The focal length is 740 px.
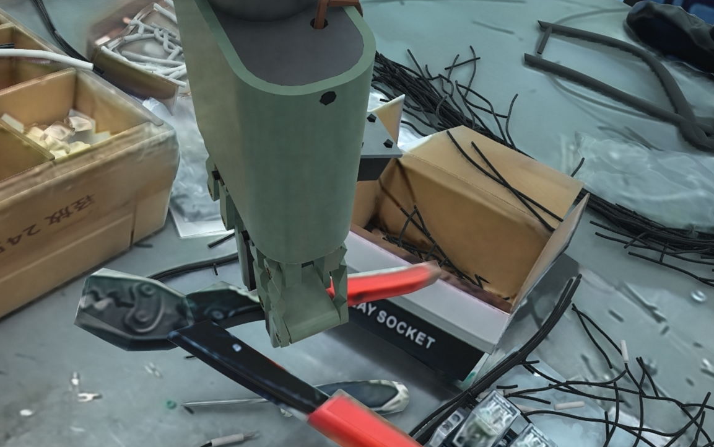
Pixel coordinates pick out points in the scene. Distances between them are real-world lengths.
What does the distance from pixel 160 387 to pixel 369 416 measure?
200 millimetres

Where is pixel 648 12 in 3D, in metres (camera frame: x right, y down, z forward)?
(0.481, -0.348, 1.234)

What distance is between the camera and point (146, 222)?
1.899 feet

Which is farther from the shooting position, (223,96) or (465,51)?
(465,51)

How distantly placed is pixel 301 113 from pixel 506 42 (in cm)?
94.0

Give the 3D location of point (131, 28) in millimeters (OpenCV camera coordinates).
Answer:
(-243, -210, 795)

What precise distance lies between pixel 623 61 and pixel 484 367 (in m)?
0.751

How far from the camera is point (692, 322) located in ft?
2.324

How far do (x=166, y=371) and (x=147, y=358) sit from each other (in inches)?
0.66

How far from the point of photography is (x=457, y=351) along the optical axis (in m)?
0.511

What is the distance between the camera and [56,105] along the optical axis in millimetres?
560

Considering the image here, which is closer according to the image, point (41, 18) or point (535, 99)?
point (41, 18)

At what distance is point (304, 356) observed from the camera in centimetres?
54.5

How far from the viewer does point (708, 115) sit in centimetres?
109.6

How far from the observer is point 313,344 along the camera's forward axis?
0.556 m

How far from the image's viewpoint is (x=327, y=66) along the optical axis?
0.212m

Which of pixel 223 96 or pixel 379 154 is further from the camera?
pixel 379 154
